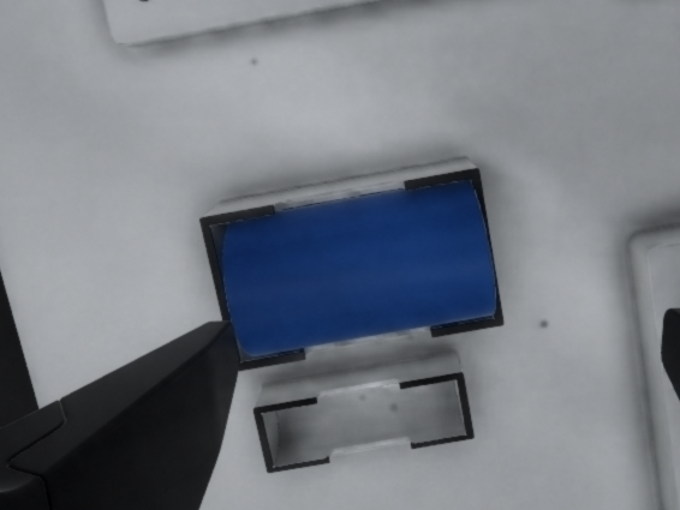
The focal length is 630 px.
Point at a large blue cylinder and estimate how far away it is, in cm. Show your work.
Location: (315, 282)
Opposite edges: (224, 290), (488, 244)
Size in pixels = sqrt((488 - 224)^2 + (290 - 244)^2) = 268 px
Physical size: about 5.8 cm
Depth = focal length * physical size / size in pixels = 630 * 5.8 / 268 = 13.6 cm
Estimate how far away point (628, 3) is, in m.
0.158
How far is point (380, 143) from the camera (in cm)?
16.3
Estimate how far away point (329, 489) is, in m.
0.178
